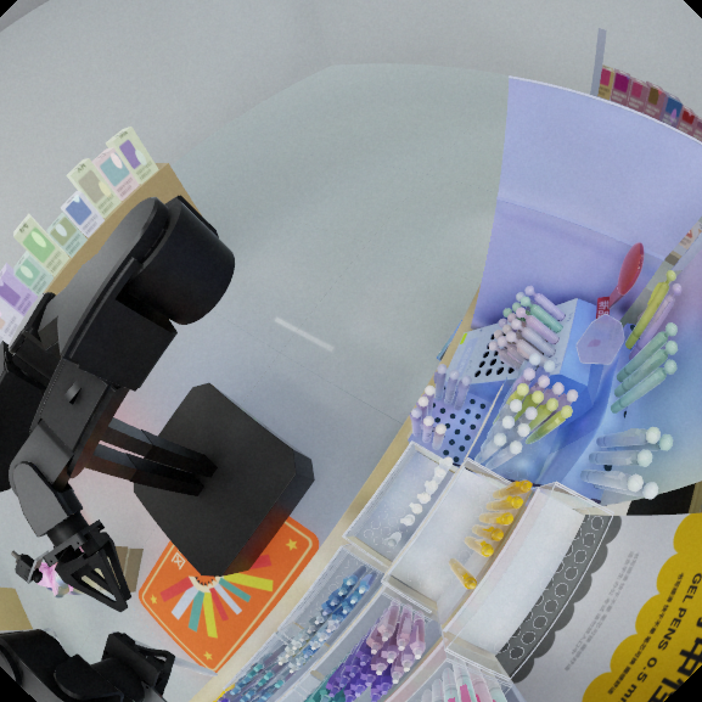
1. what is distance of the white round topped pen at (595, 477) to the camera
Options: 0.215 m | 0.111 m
0.215 m
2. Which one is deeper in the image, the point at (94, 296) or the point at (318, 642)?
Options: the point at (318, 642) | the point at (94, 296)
the point at (318, 642)
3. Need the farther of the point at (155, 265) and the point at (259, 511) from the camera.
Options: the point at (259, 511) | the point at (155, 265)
the point at (259, 511)
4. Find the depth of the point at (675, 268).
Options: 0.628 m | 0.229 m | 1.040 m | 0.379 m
0.229 m
